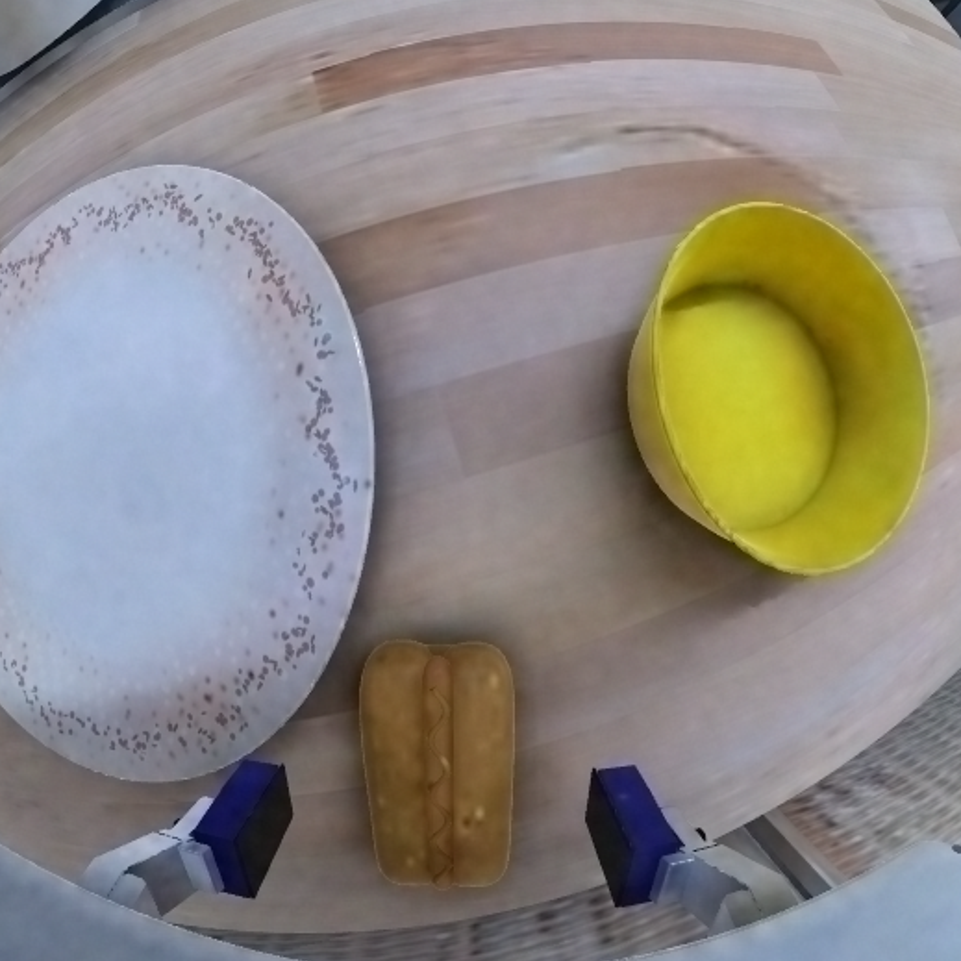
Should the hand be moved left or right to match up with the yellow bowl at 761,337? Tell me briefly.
The yellow bowl? right.
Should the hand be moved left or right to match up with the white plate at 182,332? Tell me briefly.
The white plate at 182,332? left.
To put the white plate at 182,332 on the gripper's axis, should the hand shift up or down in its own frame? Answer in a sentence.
The gripper should go up.
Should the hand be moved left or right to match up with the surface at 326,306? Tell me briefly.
The surface at 326,306? left.
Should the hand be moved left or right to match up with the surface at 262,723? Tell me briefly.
The surface at 262,723? left.
